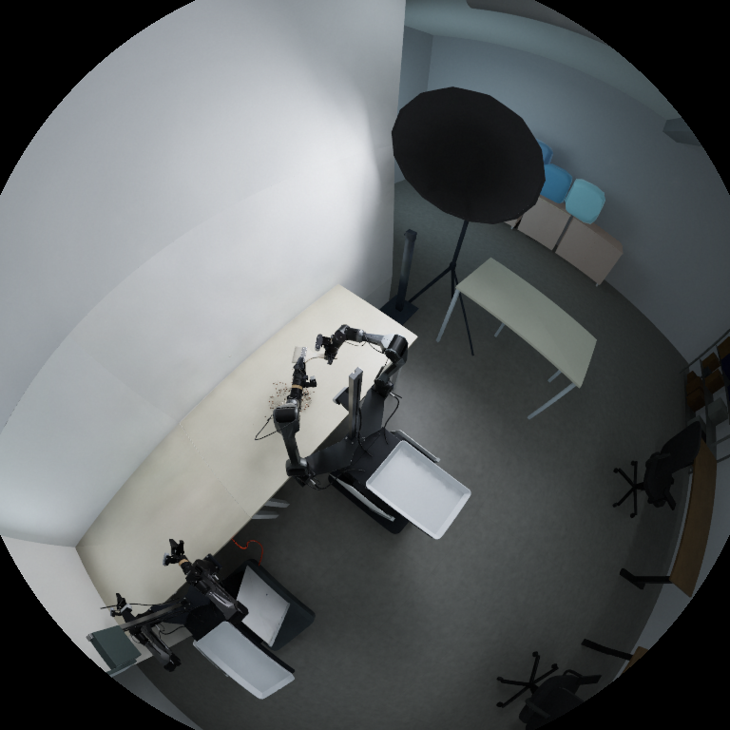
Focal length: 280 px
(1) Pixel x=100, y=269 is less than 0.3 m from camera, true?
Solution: nope
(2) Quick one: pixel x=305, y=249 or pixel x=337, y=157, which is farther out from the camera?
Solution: Pixel x=305, y=249 is the more distant one.
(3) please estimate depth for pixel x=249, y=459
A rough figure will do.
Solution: It's about 1.3 m away.
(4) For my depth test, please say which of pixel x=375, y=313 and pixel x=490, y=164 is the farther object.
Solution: Pixel x=375, y=313 is more distant.
